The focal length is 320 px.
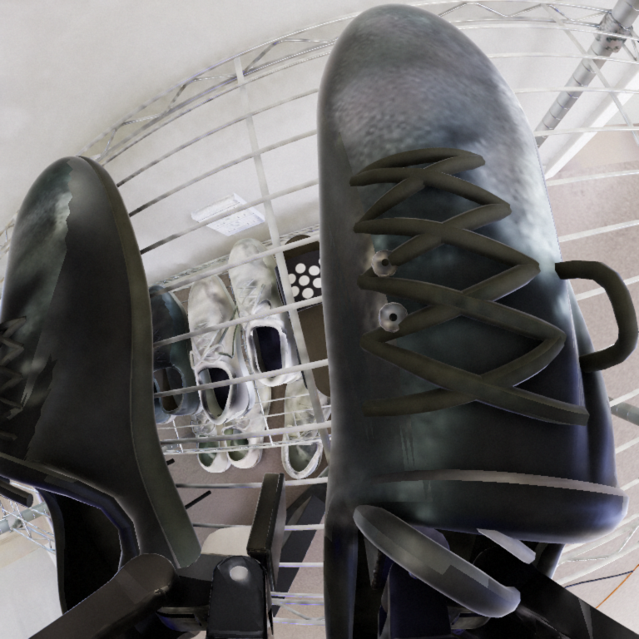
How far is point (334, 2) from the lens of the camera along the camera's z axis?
0.168 m

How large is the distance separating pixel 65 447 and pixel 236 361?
0.492 m

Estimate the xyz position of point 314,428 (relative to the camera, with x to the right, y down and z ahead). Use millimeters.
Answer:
(-2, 54, 154)

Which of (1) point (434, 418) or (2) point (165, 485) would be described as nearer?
(1) point (434, 418)

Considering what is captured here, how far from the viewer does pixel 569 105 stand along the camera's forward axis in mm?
237

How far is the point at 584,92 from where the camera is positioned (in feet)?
0.939

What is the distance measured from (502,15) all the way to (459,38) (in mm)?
163

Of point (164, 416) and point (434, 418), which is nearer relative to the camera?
point (434, 418)

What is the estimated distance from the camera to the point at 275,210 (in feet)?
1.830

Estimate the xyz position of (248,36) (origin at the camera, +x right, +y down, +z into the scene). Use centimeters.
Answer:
(-5.8, -22.9, 18.7)

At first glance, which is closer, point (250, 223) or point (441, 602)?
point (441, 602)

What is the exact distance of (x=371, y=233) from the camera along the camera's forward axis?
7.4 centimetres

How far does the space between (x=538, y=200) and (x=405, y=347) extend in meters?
0.053

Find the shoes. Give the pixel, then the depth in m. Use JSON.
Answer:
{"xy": [452, 367], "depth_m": 0.051}

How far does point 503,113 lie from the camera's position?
77 millimetres

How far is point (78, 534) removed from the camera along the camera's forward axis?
0.479 ft

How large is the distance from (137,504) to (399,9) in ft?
0.863

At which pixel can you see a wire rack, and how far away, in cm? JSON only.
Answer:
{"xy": [324, 44], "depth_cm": 17.6}

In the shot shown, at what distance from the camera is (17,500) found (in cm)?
7.8
